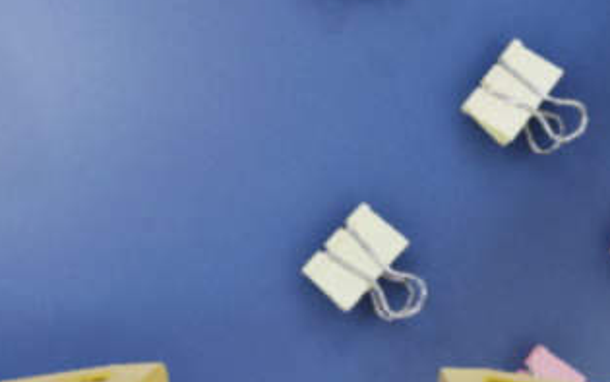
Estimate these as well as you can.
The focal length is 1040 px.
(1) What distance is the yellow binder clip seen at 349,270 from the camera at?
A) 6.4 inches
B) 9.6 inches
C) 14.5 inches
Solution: A
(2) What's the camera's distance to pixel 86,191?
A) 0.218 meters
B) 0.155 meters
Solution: B
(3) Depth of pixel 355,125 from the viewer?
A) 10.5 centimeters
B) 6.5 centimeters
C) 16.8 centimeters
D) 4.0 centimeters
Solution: C
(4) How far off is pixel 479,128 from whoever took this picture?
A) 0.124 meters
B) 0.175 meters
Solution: B
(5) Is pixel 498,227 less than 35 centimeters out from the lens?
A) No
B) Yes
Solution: B
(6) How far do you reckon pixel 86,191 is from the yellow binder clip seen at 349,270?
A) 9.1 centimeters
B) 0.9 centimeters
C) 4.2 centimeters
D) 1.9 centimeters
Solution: C
